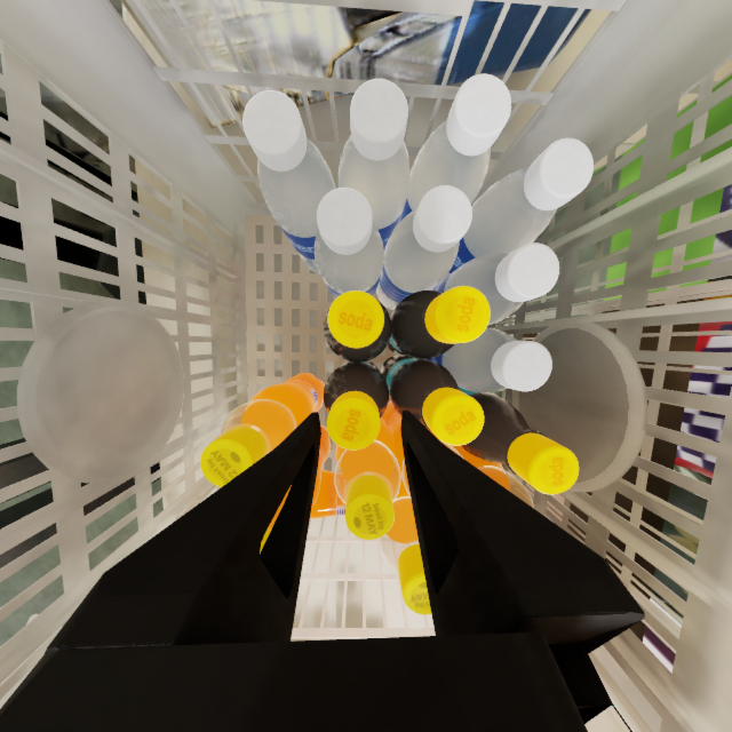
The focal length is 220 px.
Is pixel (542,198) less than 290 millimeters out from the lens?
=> Yep.
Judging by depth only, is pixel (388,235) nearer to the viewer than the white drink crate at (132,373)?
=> Nope.
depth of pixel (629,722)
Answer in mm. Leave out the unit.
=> 123
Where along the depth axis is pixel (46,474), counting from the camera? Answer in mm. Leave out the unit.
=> 107
